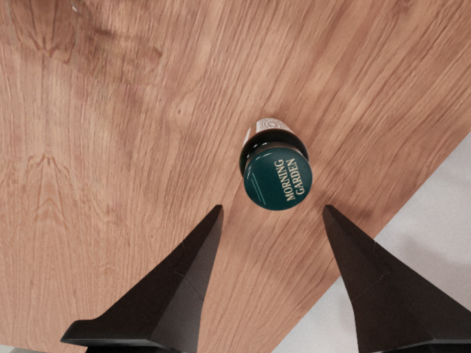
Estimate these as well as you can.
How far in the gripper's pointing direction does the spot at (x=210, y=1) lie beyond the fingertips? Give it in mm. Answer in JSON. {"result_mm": 135}
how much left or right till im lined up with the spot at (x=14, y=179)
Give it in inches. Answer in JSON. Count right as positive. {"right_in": -12}
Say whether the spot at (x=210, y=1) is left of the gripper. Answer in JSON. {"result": true}
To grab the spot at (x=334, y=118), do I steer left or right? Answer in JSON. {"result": "right"}
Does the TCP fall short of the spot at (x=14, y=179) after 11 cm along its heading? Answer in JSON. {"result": false}
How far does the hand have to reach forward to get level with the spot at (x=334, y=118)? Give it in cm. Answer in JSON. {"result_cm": 10}
